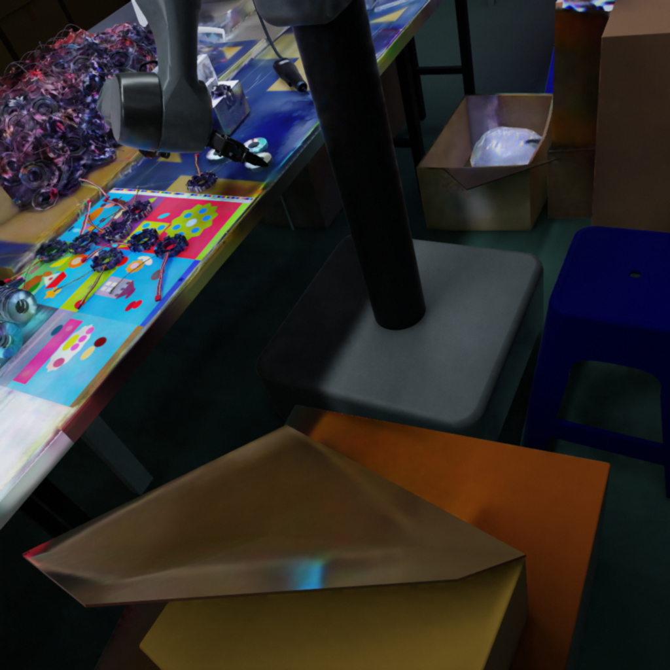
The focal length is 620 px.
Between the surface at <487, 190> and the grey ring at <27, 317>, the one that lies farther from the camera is the surface at <487, 190>.
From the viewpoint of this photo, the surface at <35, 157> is 137.8 cm away.
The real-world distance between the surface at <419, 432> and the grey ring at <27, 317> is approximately 73.9 cm.
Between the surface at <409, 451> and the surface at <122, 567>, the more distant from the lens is the surface at <409, 451>.
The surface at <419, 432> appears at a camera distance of 114.3 cm.
